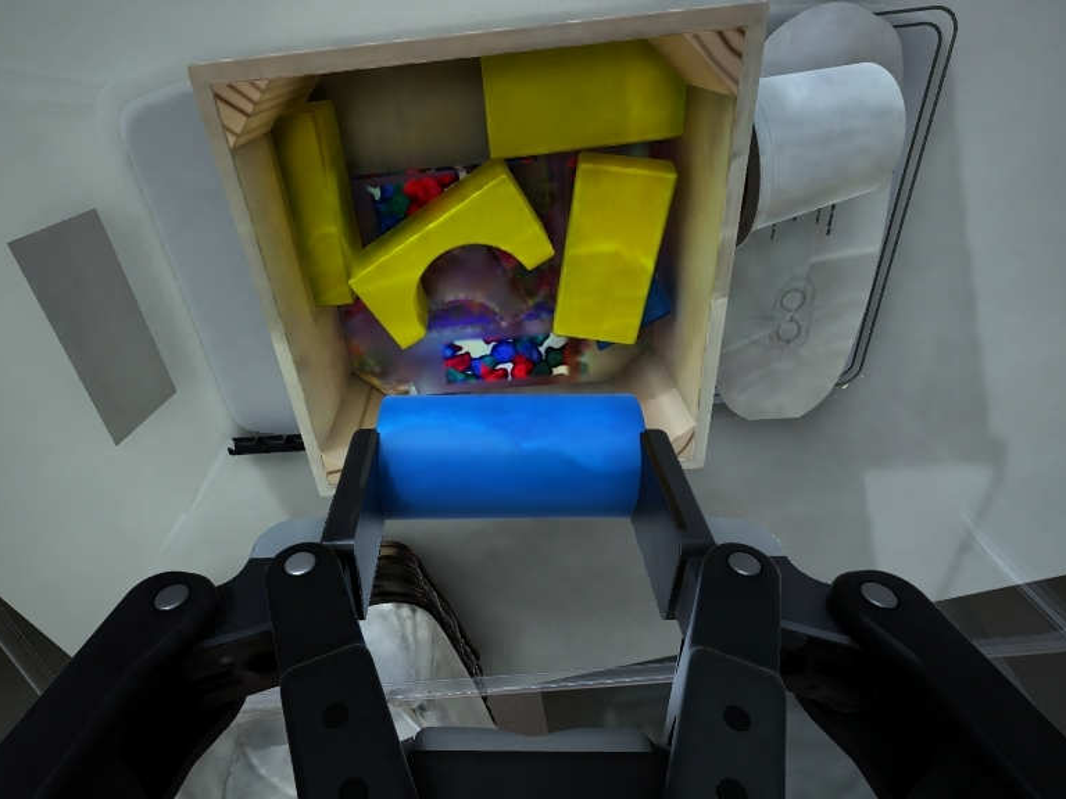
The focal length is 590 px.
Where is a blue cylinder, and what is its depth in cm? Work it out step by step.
Pixel: (510, 472)
Edge pixels: (378, 457), (641, 457)
Size in the image = 641 - 378 = 263 px
True size ≈ 5.7 cm
Distance from the camera = focal length * true size / size in the image = 590 * 5.7 / 263 = 12.8 cm
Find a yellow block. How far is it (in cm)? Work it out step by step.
Pixel: (632, 221)
Edge pixels: (601, 341), (629, 156)
Size in the image = sqrt((629 - 601)^2 + (341 - 156)^2) = 187 px
True size ≈ 6.1 cm
Distance from the camera = focal length * true size / size in the image = 590 * 6.1 / 187 = 19.2 cm
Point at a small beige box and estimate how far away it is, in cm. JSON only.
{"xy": [425, 111], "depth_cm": 19.7}
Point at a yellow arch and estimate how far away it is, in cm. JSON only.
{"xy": [483, 208], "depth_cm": 17.7}
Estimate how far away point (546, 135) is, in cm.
18.0
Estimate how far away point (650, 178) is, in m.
0.175
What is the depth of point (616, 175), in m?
0.176
